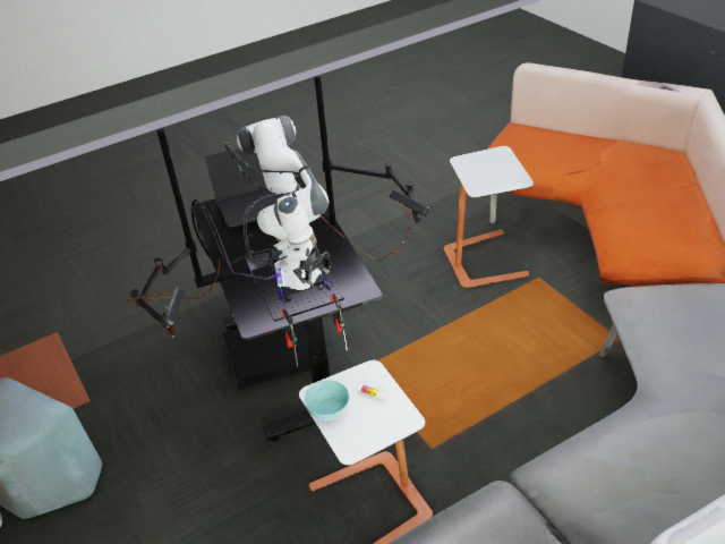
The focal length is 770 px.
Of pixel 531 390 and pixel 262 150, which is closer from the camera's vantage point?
pixel 262 150

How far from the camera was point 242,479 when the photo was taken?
345.5 centimetres

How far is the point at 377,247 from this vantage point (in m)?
4.681

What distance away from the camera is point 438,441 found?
11.642 ft

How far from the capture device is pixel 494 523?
271.5 centimetres

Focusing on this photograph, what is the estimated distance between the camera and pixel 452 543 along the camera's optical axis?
2.668m

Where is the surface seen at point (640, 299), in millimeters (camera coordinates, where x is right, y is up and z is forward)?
(1282, -128, 3543)

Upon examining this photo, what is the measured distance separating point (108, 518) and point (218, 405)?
73.0 centimetres

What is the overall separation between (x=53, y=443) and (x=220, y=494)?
73.8 cm

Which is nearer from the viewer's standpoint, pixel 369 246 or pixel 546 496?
pixel 546 496

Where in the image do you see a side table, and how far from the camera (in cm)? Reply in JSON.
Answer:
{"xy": [502, 175], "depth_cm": 407.4}

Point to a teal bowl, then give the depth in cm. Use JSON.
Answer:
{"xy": [324, 397], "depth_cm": 296.4}

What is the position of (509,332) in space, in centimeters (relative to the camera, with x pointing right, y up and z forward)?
(77.4, -32.0, 405.7)

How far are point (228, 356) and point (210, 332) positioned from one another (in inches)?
8.83

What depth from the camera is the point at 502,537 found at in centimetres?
266.9

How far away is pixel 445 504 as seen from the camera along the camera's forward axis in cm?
329.3

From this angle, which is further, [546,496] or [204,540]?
[204,540]

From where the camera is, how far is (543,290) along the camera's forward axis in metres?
4.291

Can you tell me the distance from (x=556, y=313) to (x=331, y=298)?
155.0cm
